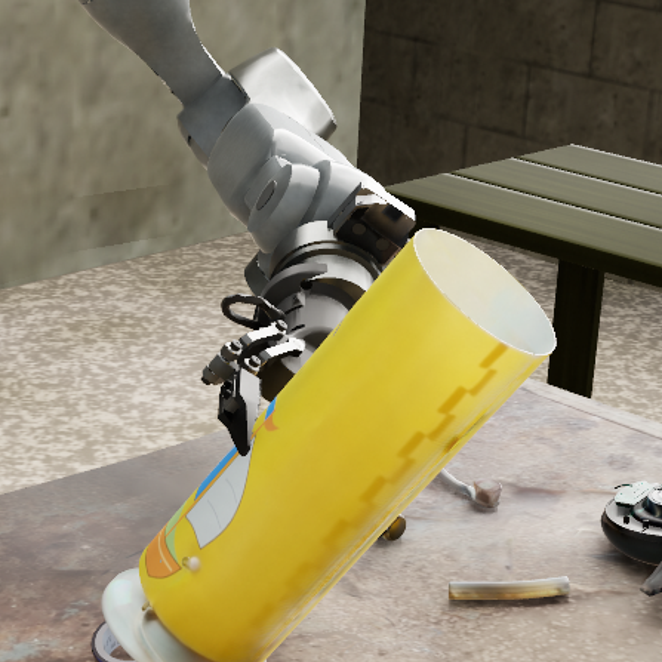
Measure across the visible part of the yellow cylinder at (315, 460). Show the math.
Real span ≈ 8.8 cm
Endpoints: (261, 413), (389, 525)
Span in the image = √((389 − 261)² + (525 − 413)²) = 170 px
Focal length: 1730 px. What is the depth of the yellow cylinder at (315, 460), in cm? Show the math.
Depth = focal length × real span / span in the image = 1730 × 8.8 / 170 = 89.6 cm
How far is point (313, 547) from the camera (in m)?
0.885
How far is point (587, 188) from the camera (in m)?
2.257
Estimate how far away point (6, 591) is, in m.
1.114
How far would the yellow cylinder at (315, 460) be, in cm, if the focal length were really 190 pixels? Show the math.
Depth = focal length × real span / span in the image = 190 × 8.8 / 170 = 9.8 cm
